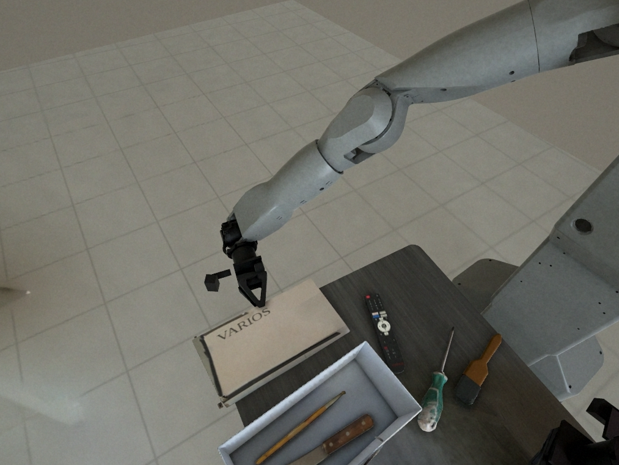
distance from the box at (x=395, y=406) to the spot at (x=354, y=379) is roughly 0.088 m
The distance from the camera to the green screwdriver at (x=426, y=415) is 0.630 m.
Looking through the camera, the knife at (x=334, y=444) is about 0.611 m away.
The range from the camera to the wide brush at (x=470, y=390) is 0.676 m.
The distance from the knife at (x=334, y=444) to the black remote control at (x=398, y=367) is 0.189 m.
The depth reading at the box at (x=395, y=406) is 0.639 m.
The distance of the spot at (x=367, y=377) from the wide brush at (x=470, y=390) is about 0.200 m.
